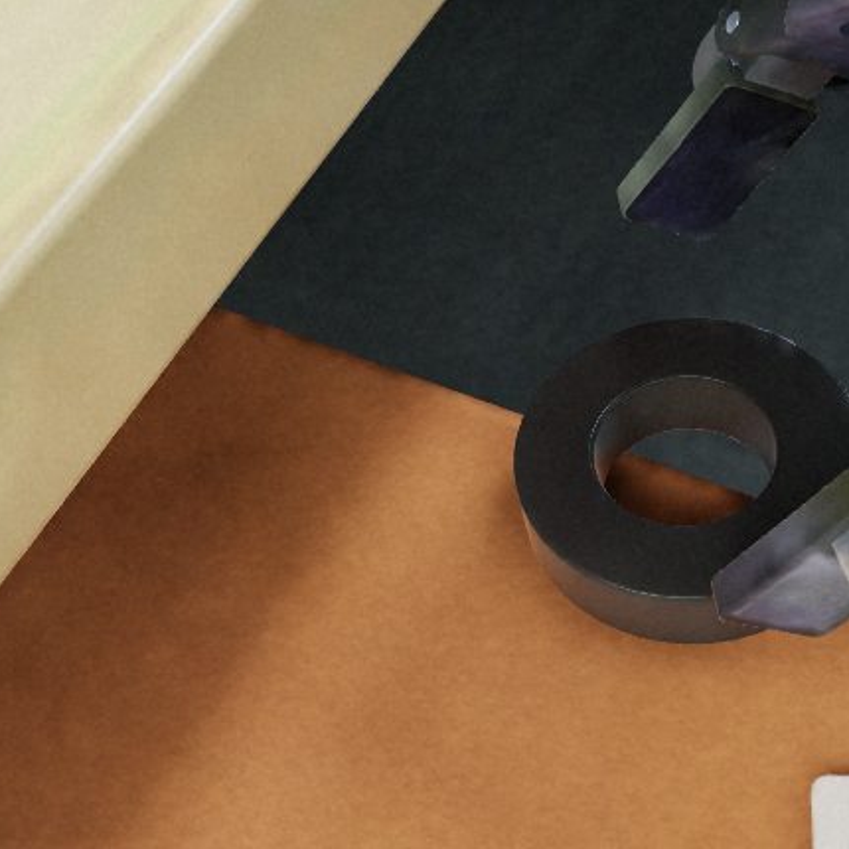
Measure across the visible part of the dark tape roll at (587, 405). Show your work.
Actual size ≈ 6.8 cm
Opposite edges: (590, 613), (759, 327)
Size in the image = √((759 - 590)² + (613 - 327)²) = 332 px
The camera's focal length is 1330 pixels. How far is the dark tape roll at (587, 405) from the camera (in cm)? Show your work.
Depth = focal length × actual size / size in the image = 1330 × 6.8 / 332 = 27.2 cm
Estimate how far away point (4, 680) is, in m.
0.290
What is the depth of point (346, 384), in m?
0.312
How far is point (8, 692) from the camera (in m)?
0.288
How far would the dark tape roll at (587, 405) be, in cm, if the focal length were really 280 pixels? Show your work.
Depth = focal length × actual size / size in the image = 280 × 6.8 / 332 = 5.7 cm
